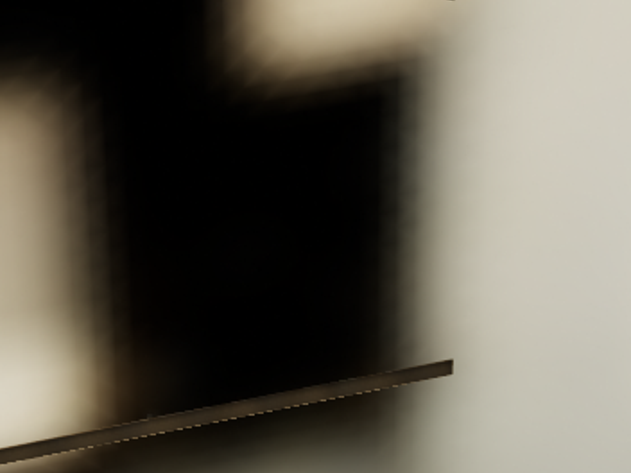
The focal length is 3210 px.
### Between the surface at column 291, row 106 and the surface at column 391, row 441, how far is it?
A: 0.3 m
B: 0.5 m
B

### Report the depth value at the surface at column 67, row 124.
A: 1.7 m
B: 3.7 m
B

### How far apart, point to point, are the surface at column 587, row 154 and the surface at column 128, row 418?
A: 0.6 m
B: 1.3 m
A

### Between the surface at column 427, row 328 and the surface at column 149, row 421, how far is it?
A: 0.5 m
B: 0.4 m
B

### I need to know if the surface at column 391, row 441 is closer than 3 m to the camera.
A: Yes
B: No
B

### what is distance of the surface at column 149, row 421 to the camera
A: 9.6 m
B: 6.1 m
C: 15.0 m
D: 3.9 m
D

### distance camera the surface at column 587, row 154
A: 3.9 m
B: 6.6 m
A

